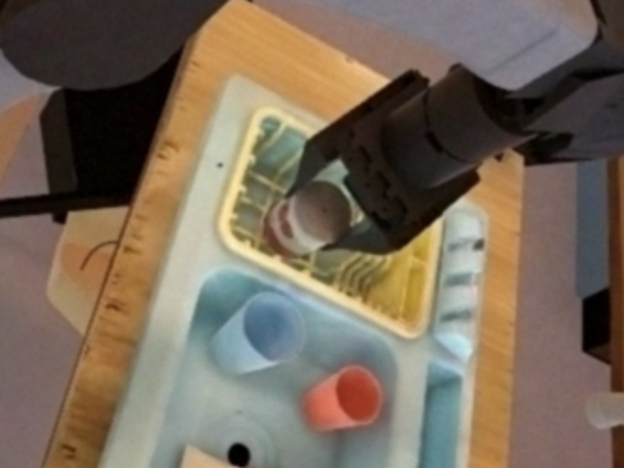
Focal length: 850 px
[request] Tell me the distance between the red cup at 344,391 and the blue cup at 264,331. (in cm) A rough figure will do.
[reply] 8 cm
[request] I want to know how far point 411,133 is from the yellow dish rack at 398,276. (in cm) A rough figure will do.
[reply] 18 cm
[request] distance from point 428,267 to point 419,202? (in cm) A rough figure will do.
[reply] 14 cm
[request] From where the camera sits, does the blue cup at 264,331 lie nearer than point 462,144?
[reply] no
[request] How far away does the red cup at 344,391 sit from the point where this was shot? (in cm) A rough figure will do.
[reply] 65 cm
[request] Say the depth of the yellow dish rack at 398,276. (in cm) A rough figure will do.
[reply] 67 cm
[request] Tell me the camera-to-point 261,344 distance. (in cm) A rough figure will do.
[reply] 63 cm
